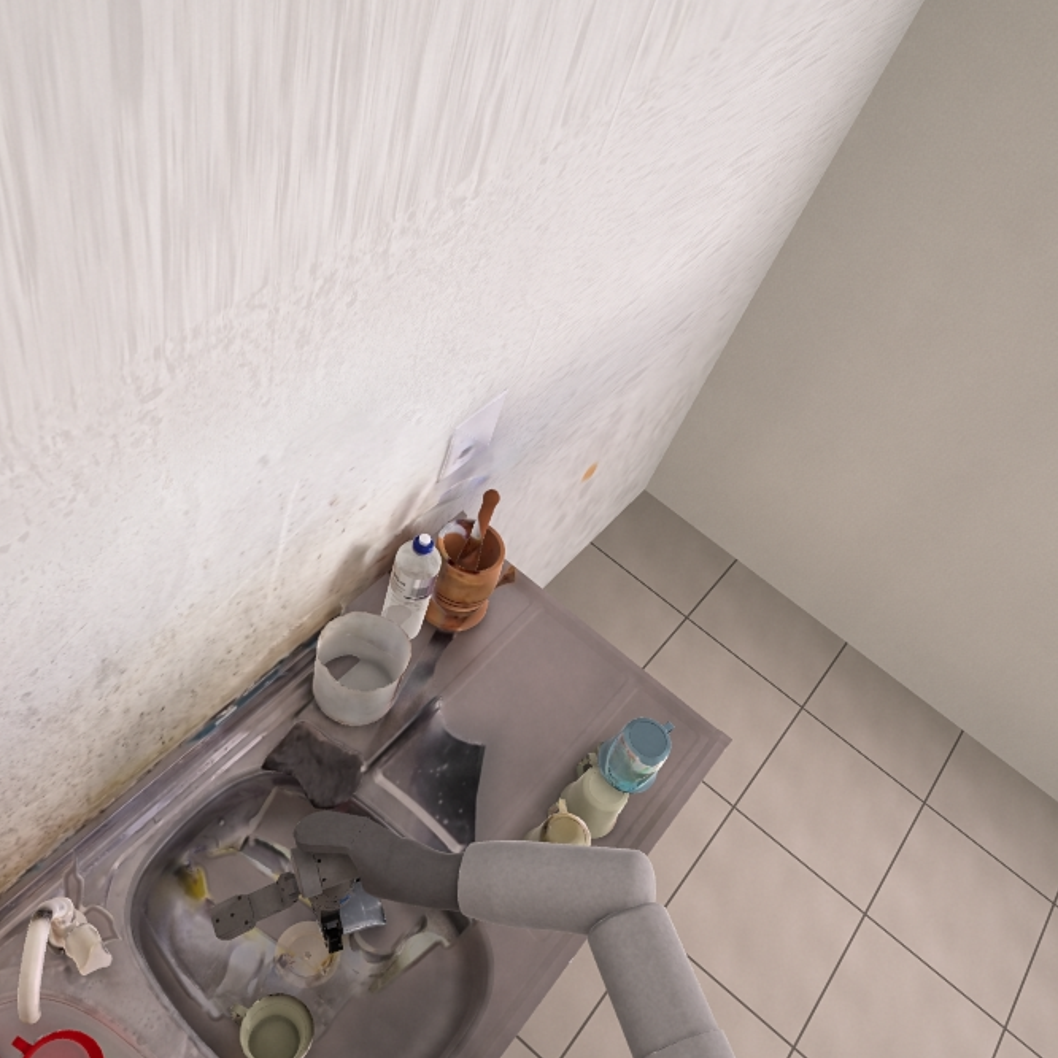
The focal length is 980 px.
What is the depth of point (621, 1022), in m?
0.91
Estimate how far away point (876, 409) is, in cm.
238.7
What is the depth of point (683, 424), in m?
2.78
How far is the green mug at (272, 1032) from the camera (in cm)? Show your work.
Physical span ≈ 8.9 cm
Opposite edges: (240, 1040), (314, 1023)
Apparent span = √((314 - 240)² + (1040 - 1023)²) = 76 px
Distance from the camera = focal length × physical span / apparent span = 980 × 8.9 / 76 = 114.8 cm
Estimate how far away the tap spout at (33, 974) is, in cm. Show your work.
Physical span ≈ 12.6 cm
Opposite edges: (21, 1021), (53, 899)
Apparent span = √((53 - 21)² + (1021 - 899)²) = 126 px
Distance from the camera = focal length × physical span / apparent span = 980 × 12.6 / 126 = 98.0 cm
